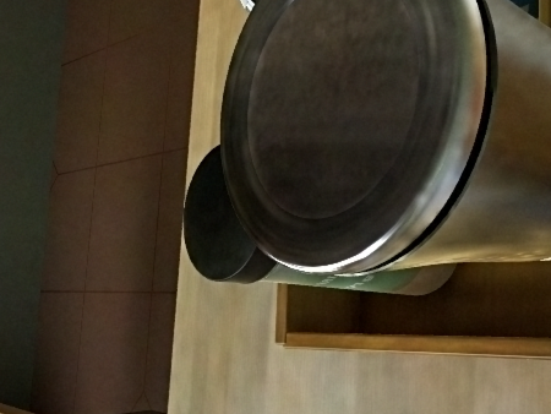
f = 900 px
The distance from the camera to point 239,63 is 0.18 m.
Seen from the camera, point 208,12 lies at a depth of 0.56 m.
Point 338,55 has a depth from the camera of 0.16 m.
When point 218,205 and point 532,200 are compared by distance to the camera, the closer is point 532,200.
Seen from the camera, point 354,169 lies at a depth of 0.15 m.
